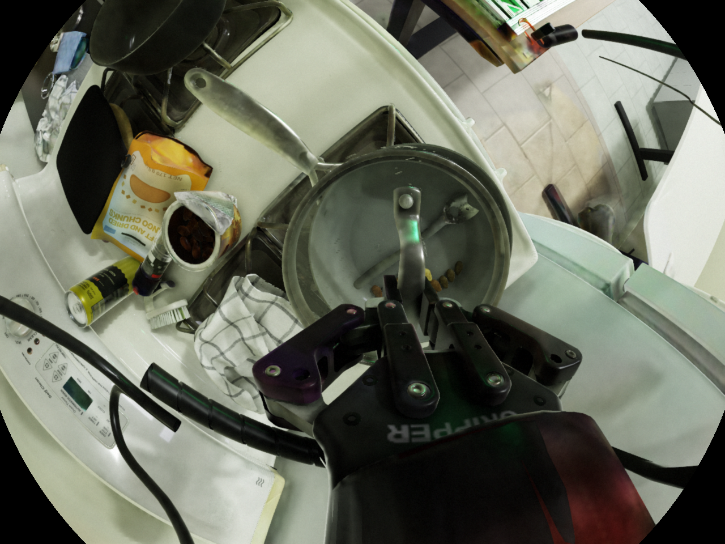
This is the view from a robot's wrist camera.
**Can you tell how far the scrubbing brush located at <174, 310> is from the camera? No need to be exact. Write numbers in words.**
Thirty-two centimetres.

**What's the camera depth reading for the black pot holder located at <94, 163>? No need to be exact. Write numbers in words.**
Twenty-one centimetres.

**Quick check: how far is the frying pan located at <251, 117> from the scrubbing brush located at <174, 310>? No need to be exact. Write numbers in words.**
Twenty-nine centimetres.

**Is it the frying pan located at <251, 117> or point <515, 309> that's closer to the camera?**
The frying pan located at <251, 117>.

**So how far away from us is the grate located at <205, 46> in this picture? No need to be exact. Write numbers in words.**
Nineteen centimetres.

